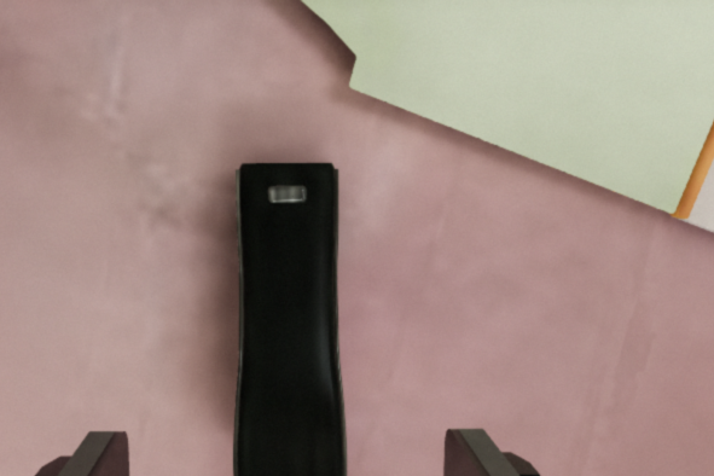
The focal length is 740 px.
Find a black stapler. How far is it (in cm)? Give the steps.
Pixel: (284, 471)
Edge pixels: (239, 342), (339, 342)
Size in pixels = 339 - 239 = 100 px
Real size: about 2.7 cm
Distance from the camera = focal length * real size / size in pixels = 740 * 2.7 / 100 = 20.0 cm
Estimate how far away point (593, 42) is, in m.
0.23
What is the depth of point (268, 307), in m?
0.20
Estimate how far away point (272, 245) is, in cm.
20.5
